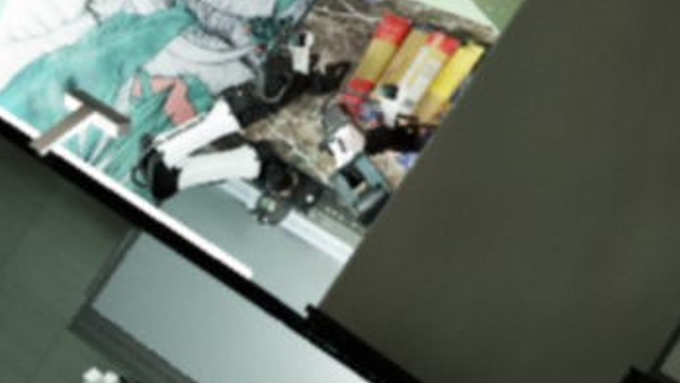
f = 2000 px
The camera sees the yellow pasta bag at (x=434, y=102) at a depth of 444 cm.
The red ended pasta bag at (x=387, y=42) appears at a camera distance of 460 cm.
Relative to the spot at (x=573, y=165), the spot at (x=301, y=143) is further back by 109 cm.
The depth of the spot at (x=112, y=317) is 472 cm.
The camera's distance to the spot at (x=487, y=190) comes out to 342 cm.
